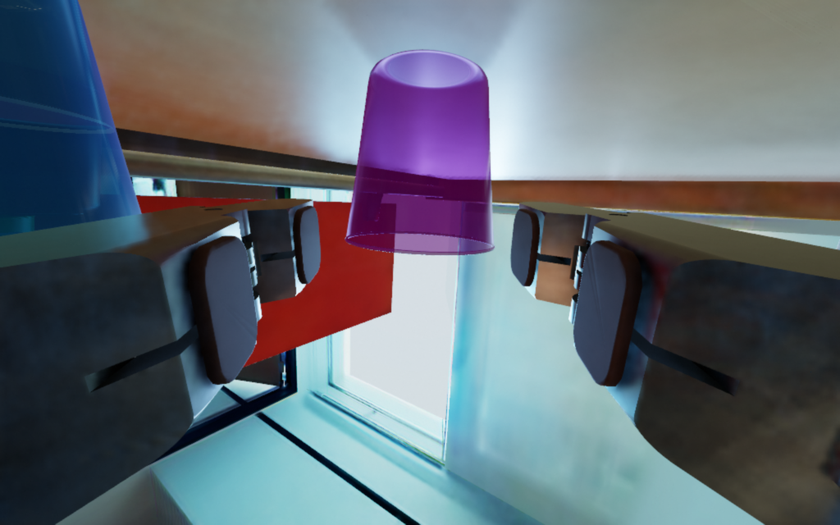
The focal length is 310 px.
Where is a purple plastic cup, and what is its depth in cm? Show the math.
Location: (414, 144)
Edges: (419, 254), (427, 49)
Span in pixels = √((427 - 419)² + (254 - 49)²) = 205 px
True span ≈ 8.2 cm
Distance = focal length × true span / span in pixels = 310 × 8.2 / 205 = 12.4 cm
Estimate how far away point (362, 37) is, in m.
0.123
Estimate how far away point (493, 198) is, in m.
0.862
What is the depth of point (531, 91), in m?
0.172
